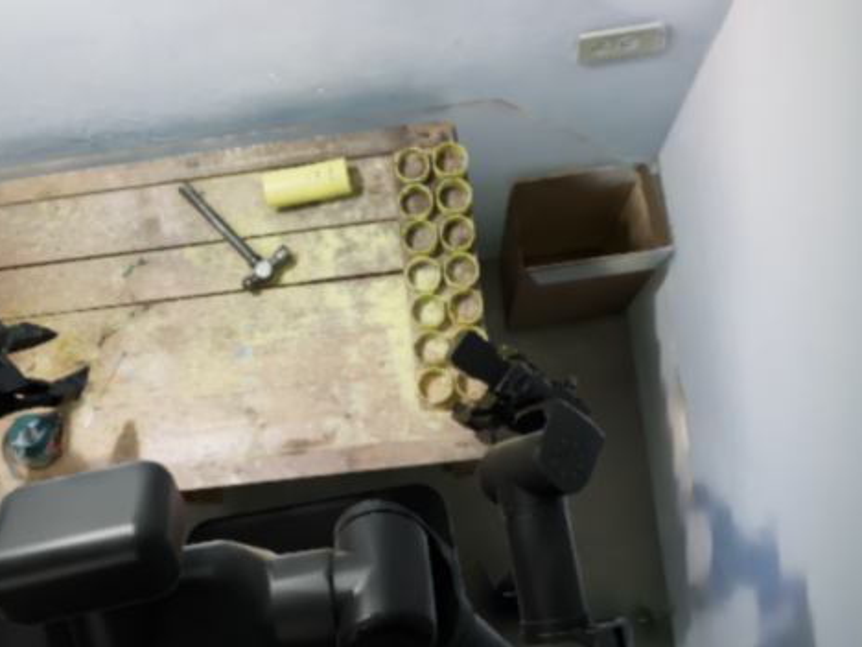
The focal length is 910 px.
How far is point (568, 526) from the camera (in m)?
1.033
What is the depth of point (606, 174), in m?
1.791
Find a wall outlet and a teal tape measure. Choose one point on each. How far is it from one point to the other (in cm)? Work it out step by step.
Wall outlet: pixel (610, 45), depth ≈ 136.0 cm
Teal tape measure: pixel (37, 428), depth ≈ 138.3 cm
Difference across the image ≈ 103.5 cm
Depth difference = 138.3 − 136.0 = 2.3 cm
Straight-line distance = √(difference across the image² + depth difference²) = √(103.5² + 2.3²) = 103.5 cm
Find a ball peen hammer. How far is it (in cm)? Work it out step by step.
Pixel: (264, 271)
Edges: (183, 186), (275, 278)
Apparent span = √((275 − 183)² + (278 − 186)²) = 130 px
Actual span ≈ 21.0 cm
Distance from the camera = focal length × actual span ÷ apparent span = 910 × 21.0 ÷ 130 = 147.0 cm
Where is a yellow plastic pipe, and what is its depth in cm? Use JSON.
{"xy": [286, 187], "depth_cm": 136.1}
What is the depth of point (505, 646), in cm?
88.5
